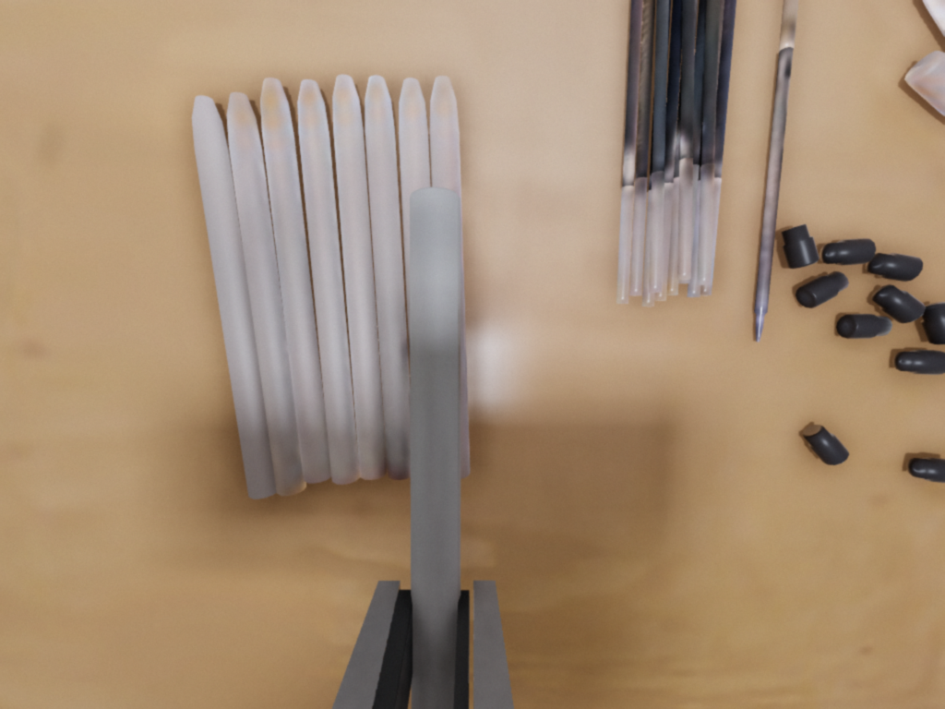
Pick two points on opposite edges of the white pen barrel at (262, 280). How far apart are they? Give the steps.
True size ~ 12.3 cm
Endpoints: (238, 92), (291, 494)
Apparent size = sqrt((291 - 238)**2 + (494 - 92)**2) = 405 px
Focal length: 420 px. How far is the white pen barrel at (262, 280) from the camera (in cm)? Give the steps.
Distance from the camera = focal length * true size / apparent size = 420 * 12.3 / 405 = 12.8 cm
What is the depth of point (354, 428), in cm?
13.7
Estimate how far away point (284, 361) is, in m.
0.133
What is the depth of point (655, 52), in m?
0.129
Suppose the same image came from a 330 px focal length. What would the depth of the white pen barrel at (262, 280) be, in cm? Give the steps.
Distance from the camera = focal length * true size / apparent size = 330 * 12.3 / 405 = 10.0 cm
